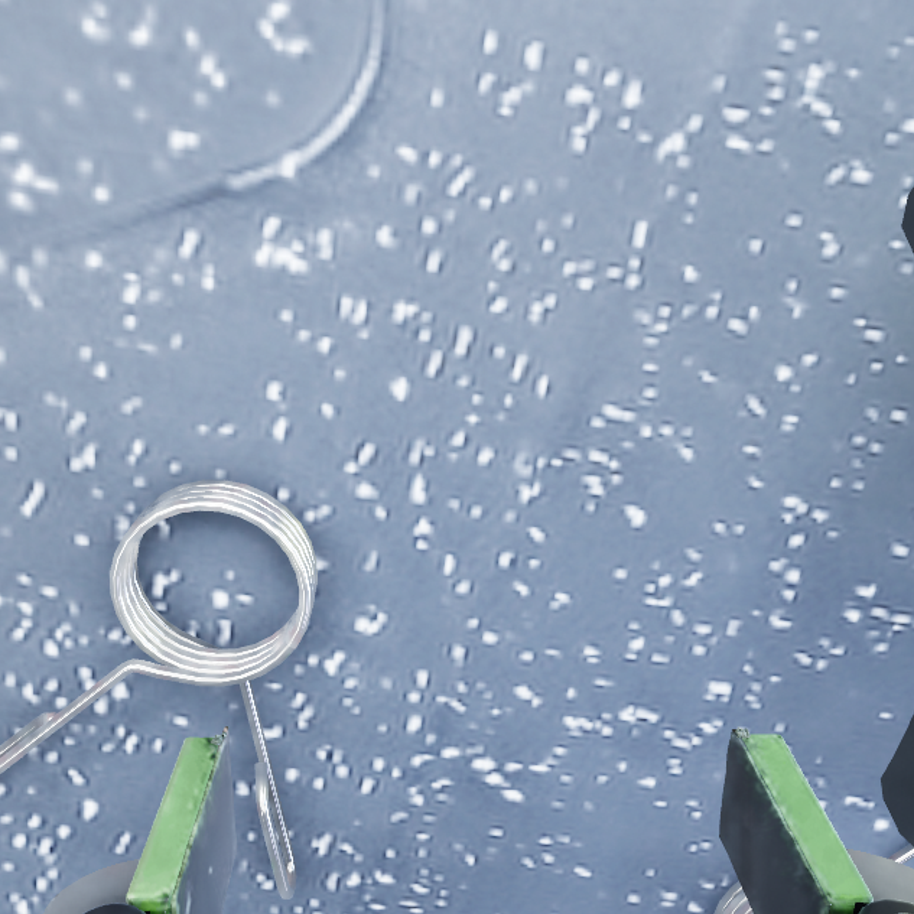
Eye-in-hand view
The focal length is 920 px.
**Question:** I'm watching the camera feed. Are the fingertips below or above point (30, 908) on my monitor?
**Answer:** Above

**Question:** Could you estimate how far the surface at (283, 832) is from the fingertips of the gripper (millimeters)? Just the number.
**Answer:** 162

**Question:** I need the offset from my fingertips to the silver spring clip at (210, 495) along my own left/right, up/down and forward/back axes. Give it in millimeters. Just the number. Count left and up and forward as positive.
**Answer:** +68, +12, +93

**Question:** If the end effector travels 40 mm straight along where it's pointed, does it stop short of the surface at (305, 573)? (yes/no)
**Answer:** Yes

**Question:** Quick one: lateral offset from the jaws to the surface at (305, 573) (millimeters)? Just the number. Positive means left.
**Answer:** +42

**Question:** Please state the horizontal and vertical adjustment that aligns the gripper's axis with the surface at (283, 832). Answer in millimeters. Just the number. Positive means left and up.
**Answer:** +54, -111

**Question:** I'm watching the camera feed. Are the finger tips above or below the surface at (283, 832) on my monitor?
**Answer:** Above

